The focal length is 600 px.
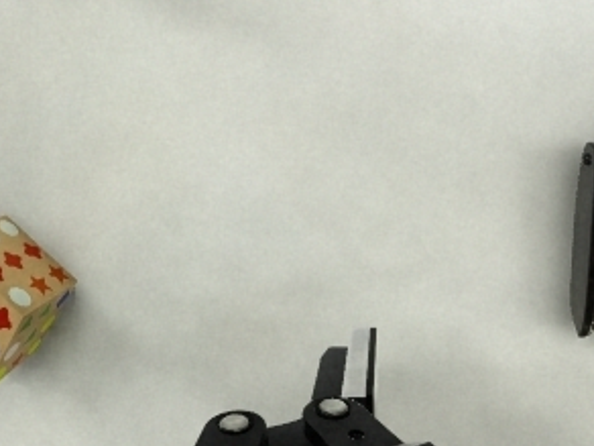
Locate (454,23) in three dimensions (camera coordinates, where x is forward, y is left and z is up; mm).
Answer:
(242, -65, 86)

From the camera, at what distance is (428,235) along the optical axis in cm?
26.3

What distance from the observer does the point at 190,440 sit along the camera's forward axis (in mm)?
305

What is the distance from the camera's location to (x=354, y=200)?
0.27 meters

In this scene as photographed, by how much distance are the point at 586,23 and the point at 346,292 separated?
0.538 feet

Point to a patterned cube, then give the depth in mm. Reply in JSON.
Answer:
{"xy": [1, 324], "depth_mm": 244}

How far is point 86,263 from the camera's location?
0.953 ft

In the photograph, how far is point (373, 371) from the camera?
0.13 meters

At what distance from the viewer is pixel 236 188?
271mm

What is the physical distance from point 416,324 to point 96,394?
175mm

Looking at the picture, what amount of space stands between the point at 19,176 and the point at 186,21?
11.5 centimetres

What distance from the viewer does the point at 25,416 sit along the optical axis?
31.9 cm

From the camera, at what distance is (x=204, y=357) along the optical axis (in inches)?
11.50

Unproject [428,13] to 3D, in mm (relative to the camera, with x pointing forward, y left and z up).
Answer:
(243, -54, 91)
